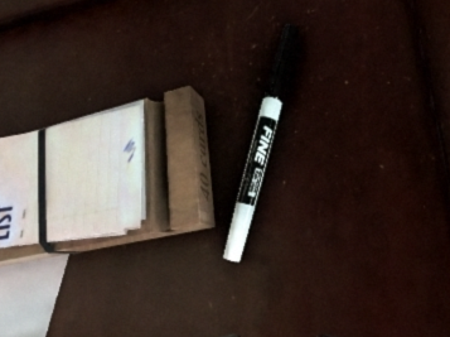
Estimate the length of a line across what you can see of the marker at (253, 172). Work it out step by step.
Actual size ≈ 8.9 cm
Edge pixels: (231, 261), (273, 97)
Size in pixels = √((273 − 231)² + (261 − 97)²) = 169 px
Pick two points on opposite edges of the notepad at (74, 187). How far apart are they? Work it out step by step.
Actual size ≈ 8.0 cm
Edge pixels: (62, 122), (86, 250)
Size in pixels = √((86 − 62)² + (250 − 122)²) = 130 px
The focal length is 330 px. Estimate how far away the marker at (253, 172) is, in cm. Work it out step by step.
Depth = focal length × actual size ÷ size in pixels = 330 × 8.9 ÷ 169 = 17.4 cm
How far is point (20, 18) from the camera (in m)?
0.270
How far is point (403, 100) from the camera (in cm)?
17.1
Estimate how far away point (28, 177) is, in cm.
19.9
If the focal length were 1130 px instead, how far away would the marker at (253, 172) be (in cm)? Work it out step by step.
Depth = focal length × actual size ÷ size in pixels = 1130 × 8.9 ÷ 169 = 59.5 cm
